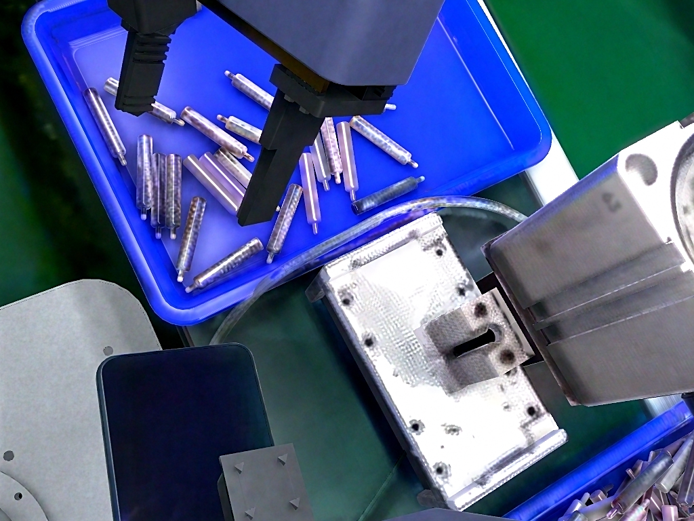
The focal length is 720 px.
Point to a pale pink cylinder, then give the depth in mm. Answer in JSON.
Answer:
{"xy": [314, 219], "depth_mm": 546}

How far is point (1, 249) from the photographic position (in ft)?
4.12

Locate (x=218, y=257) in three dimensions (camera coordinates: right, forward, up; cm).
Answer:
(-9.6, 53.5, 0.2)

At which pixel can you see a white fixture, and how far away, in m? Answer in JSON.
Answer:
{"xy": [432, 357], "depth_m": 0.476}

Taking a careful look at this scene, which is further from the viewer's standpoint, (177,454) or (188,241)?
(188,241)

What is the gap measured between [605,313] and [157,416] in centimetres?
20.7

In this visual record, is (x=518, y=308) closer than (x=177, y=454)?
Yes

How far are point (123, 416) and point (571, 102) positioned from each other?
0.49 meters

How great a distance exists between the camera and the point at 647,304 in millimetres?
239

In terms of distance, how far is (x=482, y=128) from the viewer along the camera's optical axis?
0.61 meters

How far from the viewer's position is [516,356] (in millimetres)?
420

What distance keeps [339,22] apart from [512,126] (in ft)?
1.34

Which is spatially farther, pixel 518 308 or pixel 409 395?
pixel 409 395

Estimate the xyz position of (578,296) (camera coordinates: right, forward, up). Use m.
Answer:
(0.087, 0.271, -0.014)

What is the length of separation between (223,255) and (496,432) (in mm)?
232

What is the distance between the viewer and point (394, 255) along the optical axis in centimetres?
49.9

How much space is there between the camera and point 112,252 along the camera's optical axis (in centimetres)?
129.6

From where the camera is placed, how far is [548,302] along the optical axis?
291 mm

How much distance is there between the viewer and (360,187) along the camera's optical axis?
57.1 centimetres
